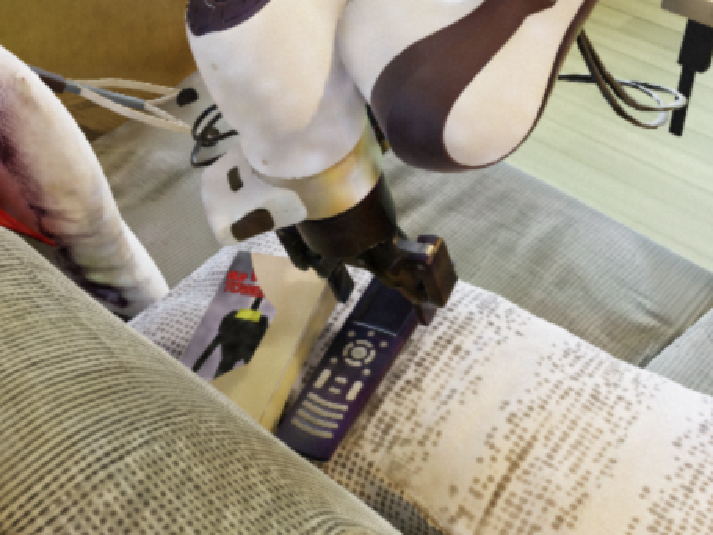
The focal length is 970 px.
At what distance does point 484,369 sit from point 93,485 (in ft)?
1.340

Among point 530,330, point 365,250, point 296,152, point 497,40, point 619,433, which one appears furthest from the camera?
point 530,330

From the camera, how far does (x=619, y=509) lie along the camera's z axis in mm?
732

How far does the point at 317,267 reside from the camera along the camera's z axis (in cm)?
81.4

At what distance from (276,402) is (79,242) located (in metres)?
0.275

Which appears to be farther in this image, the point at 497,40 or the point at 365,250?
the point at 365,250

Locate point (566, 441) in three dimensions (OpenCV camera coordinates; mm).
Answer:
(162, 134, 767)

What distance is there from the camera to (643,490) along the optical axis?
74.3 centimetres

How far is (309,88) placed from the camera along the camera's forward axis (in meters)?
0.583

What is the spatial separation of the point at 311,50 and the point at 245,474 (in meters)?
0.246

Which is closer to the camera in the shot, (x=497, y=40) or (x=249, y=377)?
(x=497, y=40)

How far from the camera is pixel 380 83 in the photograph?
548mm

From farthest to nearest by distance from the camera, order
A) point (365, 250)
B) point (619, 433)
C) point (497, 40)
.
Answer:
point (619, 433)
point (365, 250)
point (497, 40)

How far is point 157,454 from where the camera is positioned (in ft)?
1.617

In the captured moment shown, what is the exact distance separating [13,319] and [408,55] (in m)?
0.269

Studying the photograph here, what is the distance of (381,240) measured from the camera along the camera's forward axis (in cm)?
71.5

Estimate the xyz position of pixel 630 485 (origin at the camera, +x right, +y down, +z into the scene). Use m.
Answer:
(0.204, 0.163, 0.745)

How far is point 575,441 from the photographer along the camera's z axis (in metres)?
0.769

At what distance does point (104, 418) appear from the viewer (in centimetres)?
50.2

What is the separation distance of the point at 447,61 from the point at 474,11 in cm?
3.0

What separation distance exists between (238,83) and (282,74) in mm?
27

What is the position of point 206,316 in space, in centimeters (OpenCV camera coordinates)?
(-13.6, 4.4, 87.0)

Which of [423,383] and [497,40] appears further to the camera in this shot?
[423,383]
